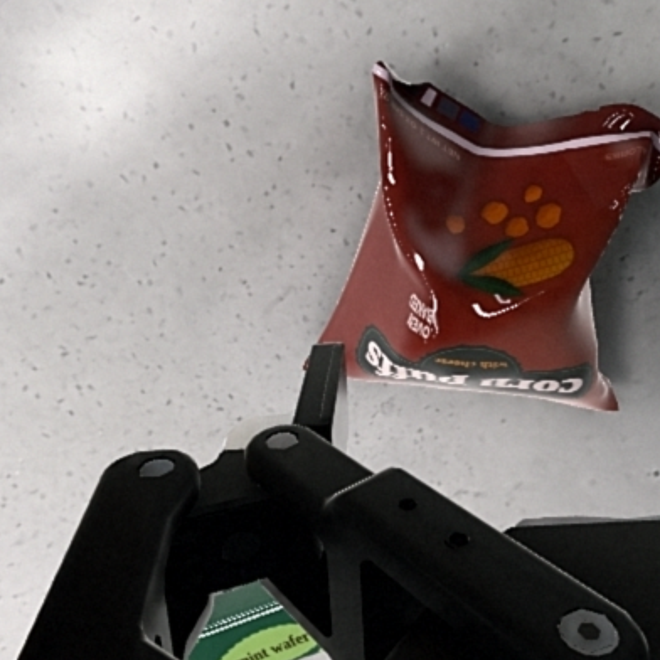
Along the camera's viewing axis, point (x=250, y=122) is 289 mm out.
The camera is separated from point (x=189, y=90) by 286 mm.
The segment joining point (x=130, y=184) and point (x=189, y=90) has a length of 47 mm.
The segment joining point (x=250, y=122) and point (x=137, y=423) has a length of 150 mm.
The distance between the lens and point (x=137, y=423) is 347 mm.
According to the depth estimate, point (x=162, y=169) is 299 mm from the camera.
